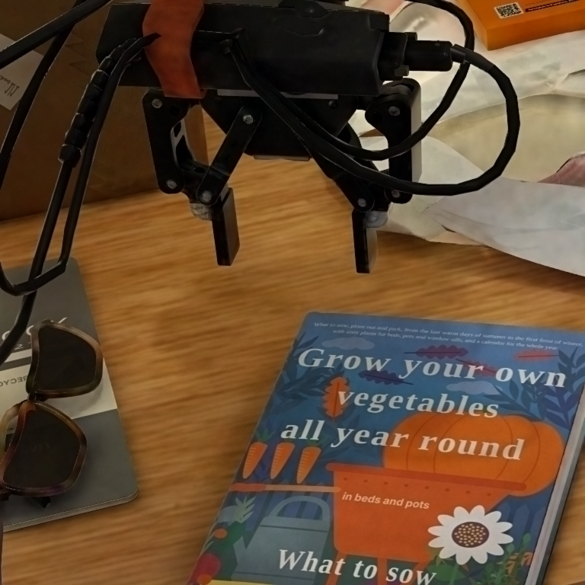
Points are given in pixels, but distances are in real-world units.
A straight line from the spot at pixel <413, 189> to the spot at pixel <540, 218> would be 23 cm long.
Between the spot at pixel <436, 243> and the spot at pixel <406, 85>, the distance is 17 cm.
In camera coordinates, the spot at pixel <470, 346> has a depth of 120 cm.
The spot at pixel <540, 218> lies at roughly 128 cm from the camera.
